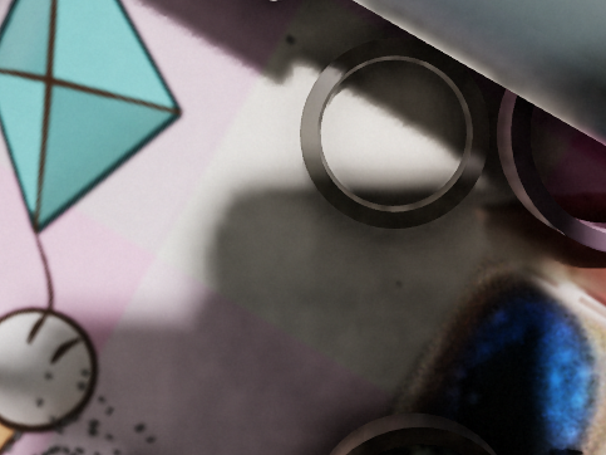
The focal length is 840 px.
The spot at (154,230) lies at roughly 10.3 centimeters from the camera.
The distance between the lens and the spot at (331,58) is 9.9 centimeters.
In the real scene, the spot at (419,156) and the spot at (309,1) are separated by 2.2 centimeters, point to point.
